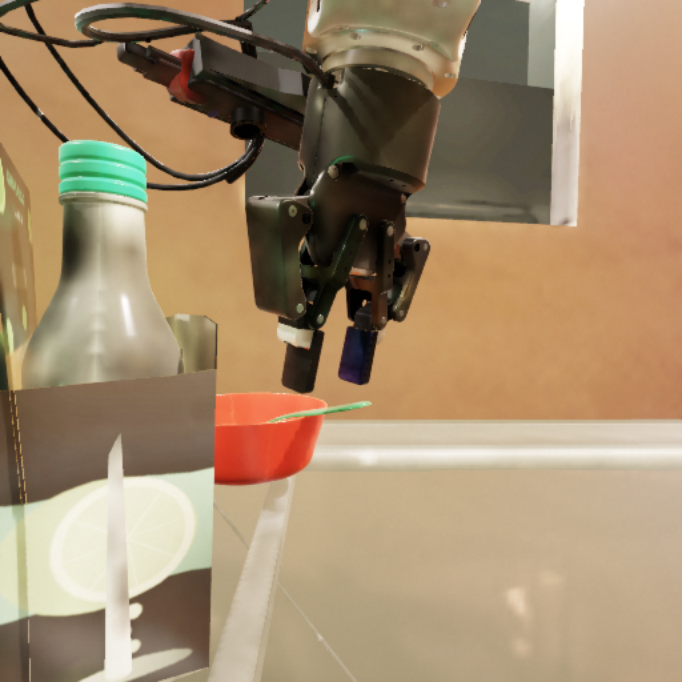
Query: Is it the green spoon @ (315, 410) or point (356, 139) that's closer to the camera?
1. the green spoon @ (315, 410)
2. point (356, 139)
Result: 2
Query: Please determine how far apart the green spoon @ (315, 410) and the green capped bottle @ (109, 339) are.
1. 4.1 in
2. 2.3 in
3. 7.1 in
Result: 3
Query: Work out which of point (308, 131) and the green capped bottle @ (109, 339) is closer to the camera.
1. point (308, 131)
2. the green capped bottle @ (109, 339)
Result: 2
Query: Range to point (141, 327)?
1. 14.7 in
2. 3.4 in
3. 5.5 in
4. 9.0 in
Result: 3
